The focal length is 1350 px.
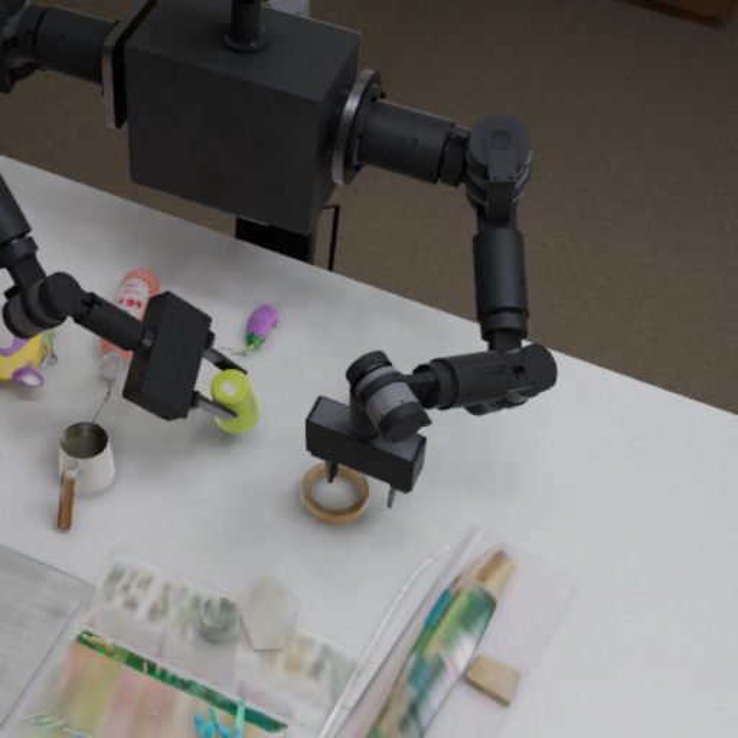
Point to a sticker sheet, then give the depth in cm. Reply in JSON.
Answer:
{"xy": [133, 613], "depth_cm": 181.4}

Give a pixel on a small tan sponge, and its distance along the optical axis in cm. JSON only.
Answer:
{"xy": [489, 681], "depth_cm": 178.2}

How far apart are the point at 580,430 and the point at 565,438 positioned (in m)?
0.03

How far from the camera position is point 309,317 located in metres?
2.20

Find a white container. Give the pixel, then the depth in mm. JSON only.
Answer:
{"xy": [85, 464], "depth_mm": 1882}

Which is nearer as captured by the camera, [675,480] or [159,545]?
[159,545]

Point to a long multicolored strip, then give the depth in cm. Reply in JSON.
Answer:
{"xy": [459, 613], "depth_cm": 185.3}

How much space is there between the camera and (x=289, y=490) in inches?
77.73

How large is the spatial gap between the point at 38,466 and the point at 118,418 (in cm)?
14.3

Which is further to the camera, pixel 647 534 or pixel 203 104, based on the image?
pixel 647 534

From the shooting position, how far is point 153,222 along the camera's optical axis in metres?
2.31

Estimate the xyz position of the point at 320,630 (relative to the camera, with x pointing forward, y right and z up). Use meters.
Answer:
(1.828, -0.066, -0.355)

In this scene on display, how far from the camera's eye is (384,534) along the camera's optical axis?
194.1cm

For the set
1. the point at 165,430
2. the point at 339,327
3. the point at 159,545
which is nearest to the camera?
the point at 159,545

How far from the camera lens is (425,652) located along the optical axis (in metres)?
1.81

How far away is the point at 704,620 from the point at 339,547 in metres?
0.53

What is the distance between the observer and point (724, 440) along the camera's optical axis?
212.1 cm

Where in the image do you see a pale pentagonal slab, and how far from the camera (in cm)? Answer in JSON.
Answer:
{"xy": [255, 604], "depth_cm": 183.5}

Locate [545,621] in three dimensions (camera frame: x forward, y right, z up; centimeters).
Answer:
(187.0, 24.5, -35.1)

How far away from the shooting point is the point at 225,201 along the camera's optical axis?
1.98m

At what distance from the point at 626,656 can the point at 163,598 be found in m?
0.64

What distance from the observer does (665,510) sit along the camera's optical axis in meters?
2.02

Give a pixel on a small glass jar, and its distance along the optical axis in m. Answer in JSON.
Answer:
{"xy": [221, 629], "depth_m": 1.771}
